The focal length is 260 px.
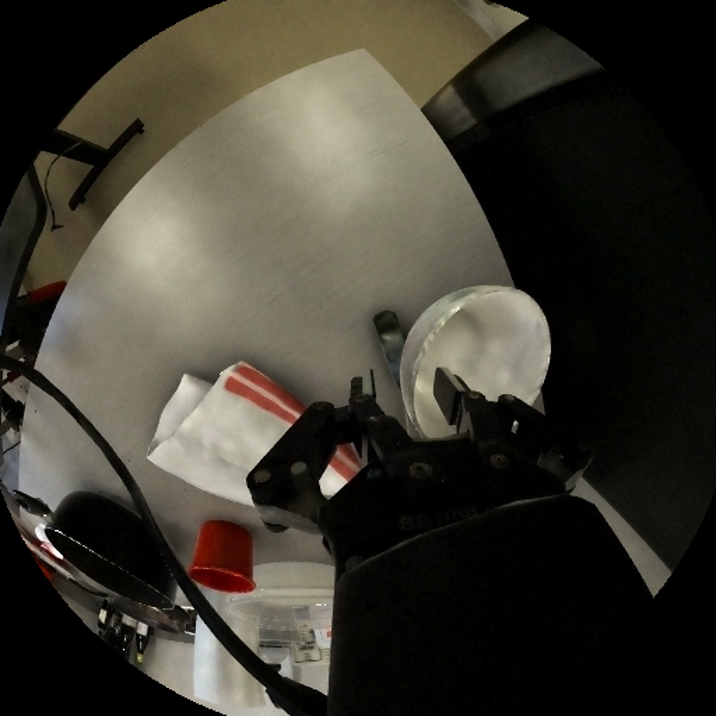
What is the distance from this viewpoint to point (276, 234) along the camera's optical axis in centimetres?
17.7

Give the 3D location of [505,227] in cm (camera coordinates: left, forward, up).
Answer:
(-18.8, 26.9, 16.6)

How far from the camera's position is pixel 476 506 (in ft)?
0.203

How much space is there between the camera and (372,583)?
0.034m

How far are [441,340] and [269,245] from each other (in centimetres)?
16.6

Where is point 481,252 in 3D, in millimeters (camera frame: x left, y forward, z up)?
(-115, 213, 98)

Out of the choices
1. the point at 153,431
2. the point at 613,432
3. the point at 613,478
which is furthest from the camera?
the point at 613,478

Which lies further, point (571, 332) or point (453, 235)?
point (571, 332)

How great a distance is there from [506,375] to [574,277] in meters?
0.146

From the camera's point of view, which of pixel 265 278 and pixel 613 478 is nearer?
pixel 265 278

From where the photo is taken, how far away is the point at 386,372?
23.7cm

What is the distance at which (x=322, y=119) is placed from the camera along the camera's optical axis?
0.146m

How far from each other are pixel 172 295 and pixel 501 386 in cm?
29.9

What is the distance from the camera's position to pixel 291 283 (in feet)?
0.632

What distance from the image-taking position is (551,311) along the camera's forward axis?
0.931ft

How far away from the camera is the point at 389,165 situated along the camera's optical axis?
17.1 cm

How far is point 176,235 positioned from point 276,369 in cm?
14.2
